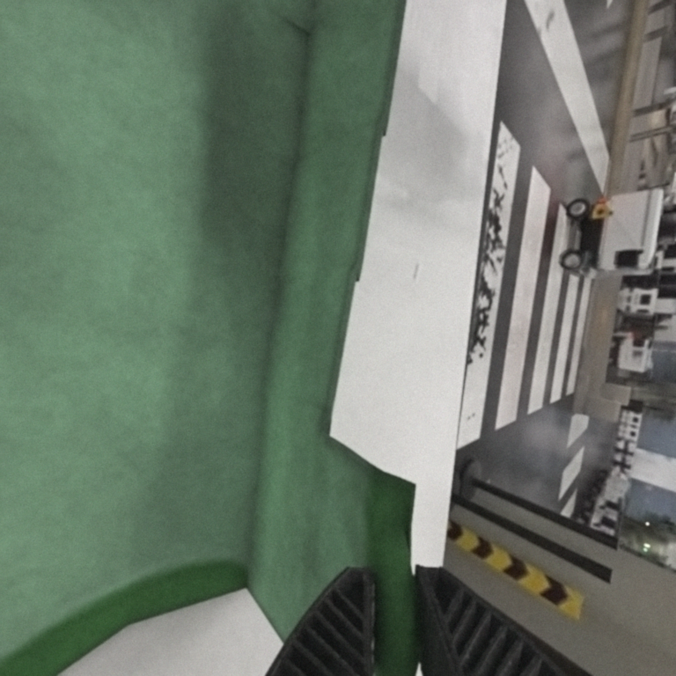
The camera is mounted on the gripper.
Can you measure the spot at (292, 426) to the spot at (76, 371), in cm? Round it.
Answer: 10 centimetres
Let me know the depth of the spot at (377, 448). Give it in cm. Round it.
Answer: 31 centimetres
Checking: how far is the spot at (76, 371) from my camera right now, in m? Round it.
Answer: 0.14 metres
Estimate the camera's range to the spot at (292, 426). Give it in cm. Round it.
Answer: 17 centimetres
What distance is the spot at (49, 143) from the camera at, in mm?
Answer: 126 millimetres
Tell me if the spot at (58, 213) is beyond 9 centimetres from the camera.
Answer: yes
